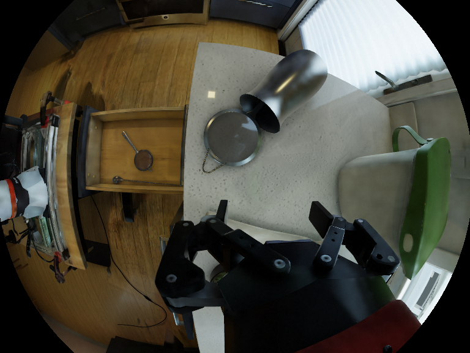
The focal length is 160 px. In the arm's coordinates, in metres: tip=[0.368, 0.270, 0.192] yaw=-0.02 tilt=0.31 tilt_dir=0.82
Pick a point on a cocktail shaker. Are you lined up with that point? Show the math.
Cocktail shaker: pixel (298, 88)
Spot straight below the gripper: (243, 189)
Error right in the image ≈ 0.059 m
Error up in the image ≈ 0.155 m
Image right, in the arm's axes = (cos(yaw), sin(yaw)) = (cos(-0.02), sin(-0.02)) = (1.000, -0.020)
Image up, in the arm's axes = (-sin(yaw), cos(yaw)) = (0.020, 1.000)
Move = error right * image right + error up * image up = 0.059 * (1.000, -0.020) + 0.155 * (0.020, 1.000) = (0.062, 0.154) m
Goal = tip + move = (0.368, 0.270) + (0.062, 0.154) = (0.430, 0.424) m
Length of the move = sqrt(0.062^2 + 0.154^2) = 0.166 m
Lined up (within 0.02 m)? 0.166 >= 0.02, so no
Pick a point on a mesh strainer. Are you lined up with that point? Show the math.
Mesh strainer: pixel (227, 132)
Spot straight below the gripper: (243, 189)
Error right in the image ≈ -0.038 m
Error up in the image ≈ 0.081 m
Image right, in the arm's axes = (cos(yaw), sin(yaw)) = (cos(-0.02), sin(-0.02)) = (1.000, -0.020)
Image up, in the arm's axes = (-sin(yaw), cos(yaw)) = (0.020, 1.000)
Move = error right * image right + error up * image up = -0.038 * (1.000, -0.020) + 0.081 * (0.020, 1.000) = (-0.036, 0.082) m
Goal = tip + move = (0.368, 0.270) + (-0.036, 0.082) = (0.332, 0.352) m
Length of the move = sqrt((-0.036)^2 + 0.082^2) = 0.090 m
Lined up (within 0.02 m)? 0.090 >= 0.02, so no
